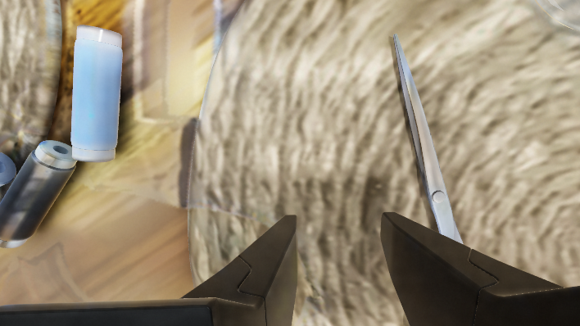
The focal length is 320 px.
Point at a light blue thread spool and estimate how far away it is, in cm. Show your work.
Pixel: (90, 75)
Endpoints: (92, 161), (99, 27)
Span in pixels = sqrt((99 - 92)^2 + (161 - 27)^2) = 134 px
Real span ≈ 5.5 cm
Depth = focal length * real span / span in pixels = 320 * 5.5 / 134 = 13.1 cm
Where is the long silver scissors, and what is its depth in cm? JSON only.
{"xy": [433, 170], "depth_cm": 13.0}
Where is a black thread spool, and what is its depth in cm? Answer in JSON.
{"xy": [34, 180], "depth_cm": 13.6}
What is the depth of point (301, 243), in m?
0.144
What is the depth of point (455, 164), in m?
0.134
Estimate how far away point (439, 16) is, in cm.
12.6
